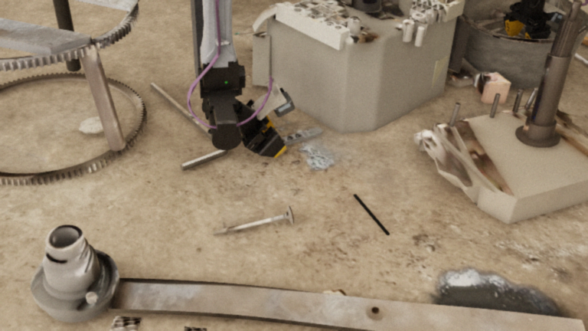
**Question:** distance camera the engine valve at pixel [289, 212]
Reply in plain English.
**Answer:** 1.068 meters.

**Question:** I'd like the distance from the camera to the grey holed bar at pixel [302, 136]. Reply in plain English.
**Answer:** Approximately 1.299 meters.

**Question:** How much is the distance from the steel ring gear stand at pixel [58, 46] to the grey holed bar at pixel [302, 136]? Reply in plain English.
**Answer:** I'd say 0.531 meters.

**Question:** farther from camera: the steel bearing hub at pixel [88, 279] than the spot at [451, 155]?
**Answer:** Nope.

